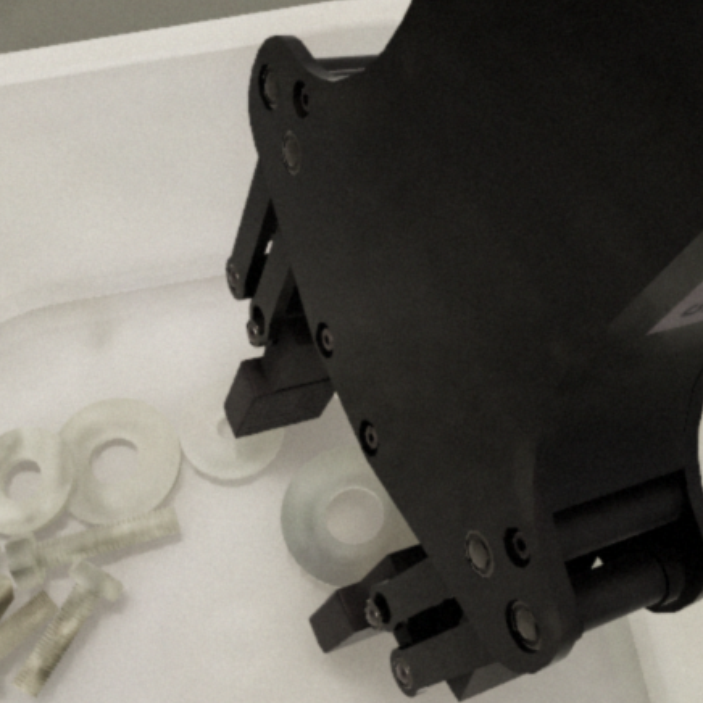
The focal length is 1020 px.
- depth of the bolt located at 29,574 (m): 0.190
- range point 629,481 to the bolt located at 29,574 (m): 0.122
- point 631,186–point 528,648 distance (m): 0.056
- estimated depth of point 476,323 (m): 0.110
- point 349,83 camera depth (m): 0.124
